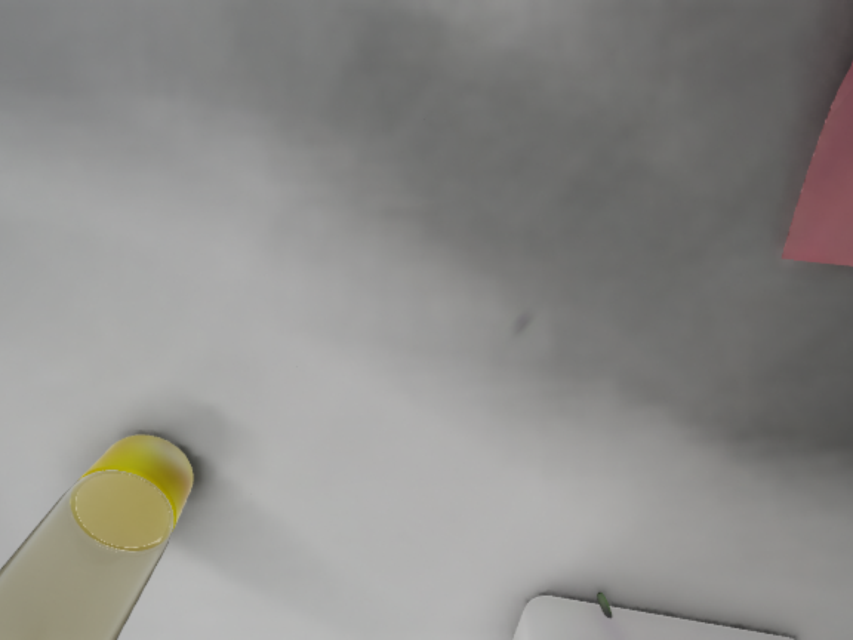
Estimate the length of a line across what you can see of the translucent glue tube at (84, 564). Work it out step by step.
Actual span ≈ 2.4 cm
Edge pixels: (37, 524), (134, 606)
Apparent span = √((134 - 37)² + (606 - 524)²) = 127 px
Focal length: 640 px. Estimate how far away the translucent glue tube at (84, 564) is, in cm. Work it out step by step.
Depth = focal length · actual span / apparent span = 640 · 2.4 / 127 = 12.1 cm
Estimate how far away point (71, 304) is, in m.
0.138
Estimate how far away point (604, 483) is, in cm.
15.6
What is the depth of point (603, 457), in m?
0.153
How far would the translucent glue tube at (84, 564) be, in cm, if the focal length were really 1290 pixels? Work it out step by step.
Depth = focal length · actual span / apparent span = 1290 · 2.4 / 127 = 24.4 cm
